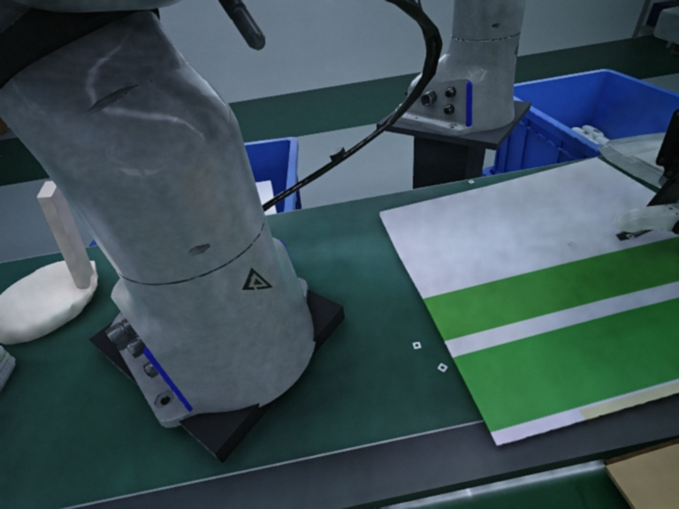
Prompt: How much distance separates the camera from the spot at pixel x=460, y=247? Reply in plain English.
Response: 44.7 centimetres from the camera.

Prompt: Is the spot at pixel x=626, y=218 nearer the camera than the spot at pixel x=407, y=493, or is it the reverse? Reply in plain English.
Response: The spot at pixel x=407, y=493 is closest.

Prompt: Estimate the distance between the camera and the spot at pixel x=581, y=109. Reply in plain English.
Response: Depth: 133.6 centimetres.

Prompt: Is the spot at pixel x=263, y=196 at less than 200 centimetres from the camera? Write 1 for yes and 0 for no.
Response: 1

